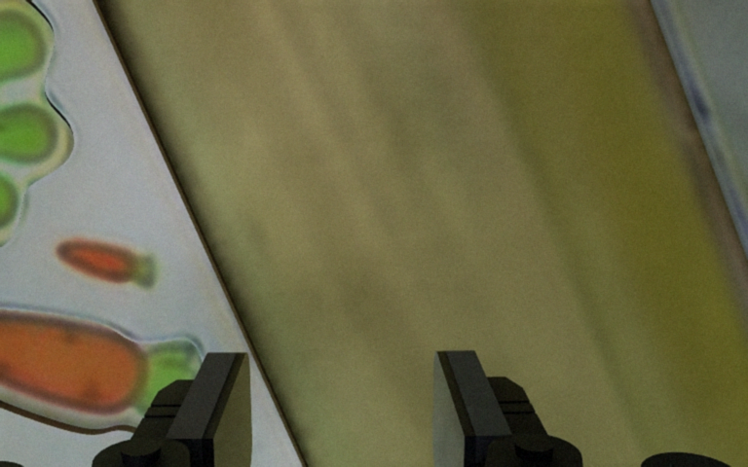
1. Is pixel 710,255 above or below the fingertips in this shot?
Above.
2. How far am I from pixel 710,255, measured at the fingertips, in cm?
12.8 cm.
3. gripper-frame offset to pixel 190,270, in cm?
3.9 cm left, 0.6 cm up, 7.5 cm forward.
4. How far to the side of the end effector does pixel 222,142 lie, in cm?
3.1 cm left.
